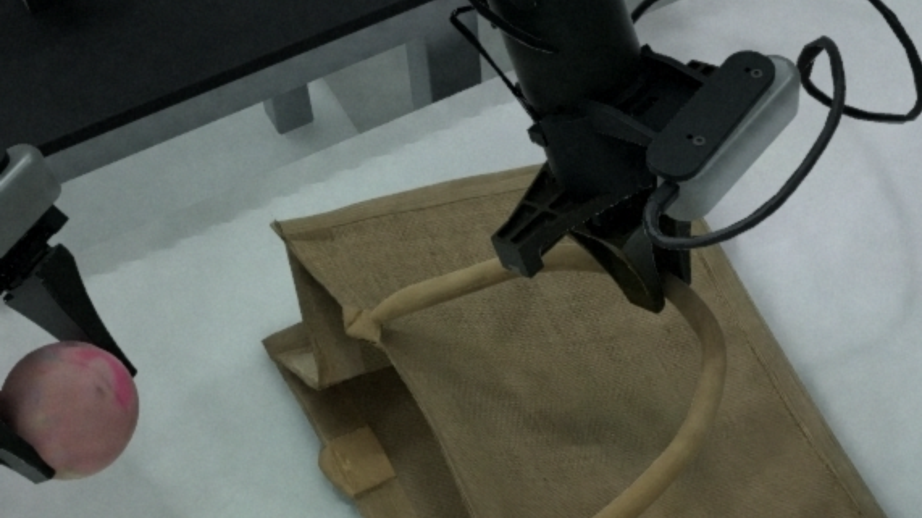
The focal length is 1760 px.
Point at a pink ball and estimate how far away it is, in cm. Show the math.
Position in the image: (96, 412)
Endpoints: (28, 353), (117, 456)
Apparent span = √((117 − 28)² + (456 − 353)²) = 136 px
True span ≈ 6.5 cm
Depth = focal length × true span / apparent span = 1760 × 6.5 / 136 = 84.1 cm
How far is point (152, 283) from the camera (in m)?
1.08
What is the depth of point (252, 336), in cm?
105.8
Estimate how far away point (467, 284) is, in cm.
88.9
